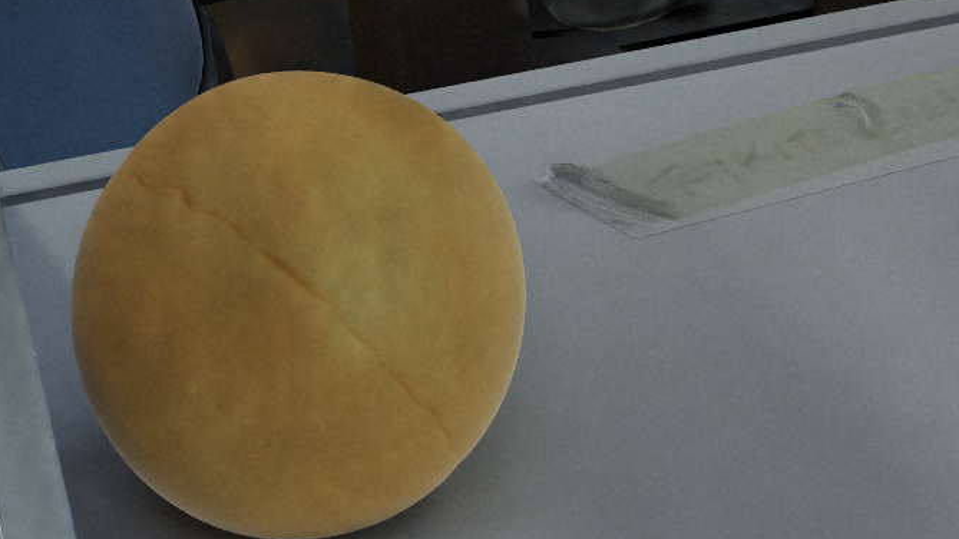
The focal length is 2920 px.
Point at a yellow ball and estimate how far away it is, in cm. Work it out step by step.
Location: (257, 347)
Edge pixels: (132, 469), (464, 137)
Span in the image = sqrt((464 - 132)**2 + (469 - 137)**2) = 470 px
True span ~ 6.5 cm
Distance = focal length * true span / span in the image = 2920 * 6.5 / 470 = 40.4 cm
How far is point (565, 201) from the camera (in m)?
0.50
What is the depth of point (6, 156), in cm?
110.2
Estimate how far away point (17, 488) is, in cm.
35.1
